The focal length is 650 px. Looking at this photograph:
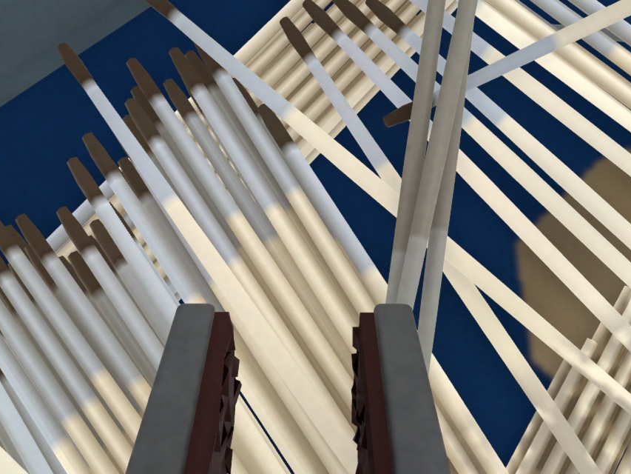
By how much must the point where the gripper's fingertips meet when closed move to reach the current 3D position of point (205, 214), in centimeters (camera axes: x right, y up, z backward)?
(-2.4, 2.3, -6.0)

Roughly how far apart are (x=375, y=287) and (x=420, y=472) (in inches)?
3.35

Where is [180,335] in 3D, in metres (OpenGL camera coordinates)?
(-0.018, -0.013, -0.087)

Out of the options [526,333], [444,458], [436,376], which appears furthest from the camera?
[526,333]

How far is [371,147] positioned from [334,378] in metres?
0.061

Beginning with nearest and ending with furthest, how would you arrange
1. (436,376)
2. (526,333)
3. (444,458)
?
(444,458), (436,376), (526,333)

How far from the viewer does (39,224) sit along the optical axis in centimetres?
18.4

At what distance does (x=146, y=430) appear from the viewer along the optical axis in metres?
0.074

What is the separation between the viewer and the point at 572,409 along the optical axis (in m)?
0.169

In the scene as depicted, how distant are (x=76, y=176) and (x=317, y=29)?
3.04 inches

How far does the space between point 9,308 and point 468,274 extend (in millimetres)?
112

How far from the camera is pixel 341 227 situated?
0.156 m

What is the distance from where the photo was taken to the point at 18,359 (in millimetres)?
154

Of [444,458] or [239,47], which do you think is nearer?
[444,458]

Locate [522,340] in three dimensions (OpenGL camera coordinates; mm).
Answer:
(57, -28, -177)

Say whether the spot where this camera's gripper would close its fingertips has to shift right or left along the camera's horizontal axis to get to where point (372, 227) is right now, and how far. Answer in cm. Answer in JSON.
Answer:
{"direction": "right", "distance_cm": 1.9}

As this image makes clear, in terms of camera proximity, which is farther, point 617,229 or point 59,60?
point 59,60

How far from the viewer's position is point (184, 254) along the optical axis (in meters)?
0.159

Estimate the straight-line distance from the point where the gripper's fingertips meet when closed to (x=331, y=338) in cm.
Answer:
5.8

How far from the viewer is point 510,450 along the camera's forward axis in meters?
0.171

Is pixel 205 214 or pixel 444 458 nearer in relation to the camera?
pixel 444 458

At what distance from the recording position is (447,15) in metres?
0.179

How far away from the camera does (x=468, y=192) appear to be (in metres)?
0.186

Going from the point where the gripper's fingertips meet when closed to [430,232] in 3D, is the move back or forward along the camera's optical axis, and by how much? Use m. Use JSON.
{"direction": "forward", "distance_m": 0.056}

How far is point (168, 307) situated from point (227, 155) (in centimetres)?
4.4

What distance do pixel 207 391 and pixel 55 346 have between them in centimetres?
8.5

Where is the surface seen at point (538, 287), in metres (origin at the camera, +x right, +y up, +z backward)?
(0.062, -0.014, -0.180)
